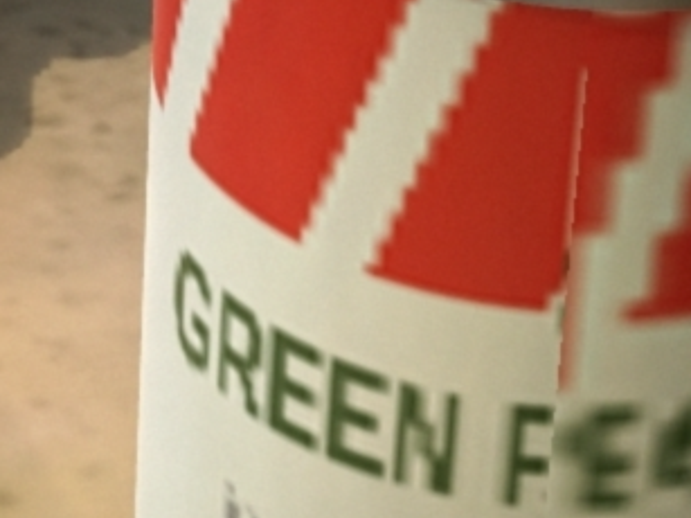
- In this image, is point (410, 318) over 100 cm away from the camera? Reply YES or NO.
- NO.
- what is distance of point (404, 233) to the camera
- 45.0 cm.
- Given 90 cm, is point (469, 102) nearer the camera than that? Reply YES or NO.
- YES.
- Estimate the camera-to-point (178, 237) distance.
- 47.4 cm.
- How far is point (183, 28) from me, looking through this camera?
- 46.2 cm.
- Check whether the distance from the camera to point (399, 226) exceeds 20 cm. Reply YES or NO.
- YES.
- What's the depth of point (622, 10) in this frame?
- 43.2 cm.
